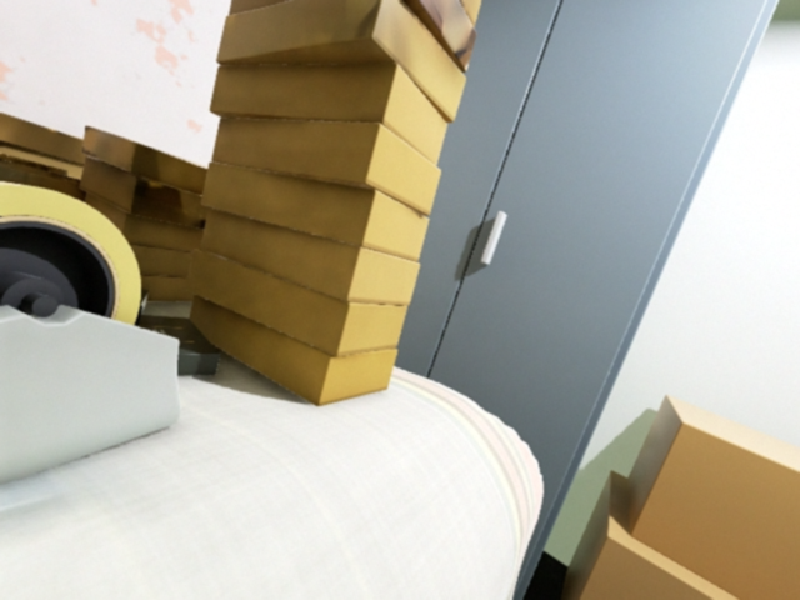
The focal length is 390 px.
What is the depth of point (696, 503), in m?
0.90
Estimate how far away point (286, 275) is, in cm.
34.7
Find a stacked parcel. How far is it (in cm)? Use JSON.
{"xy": [353, 41], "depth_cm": 27.5}
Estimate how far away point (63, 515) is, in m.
0.15
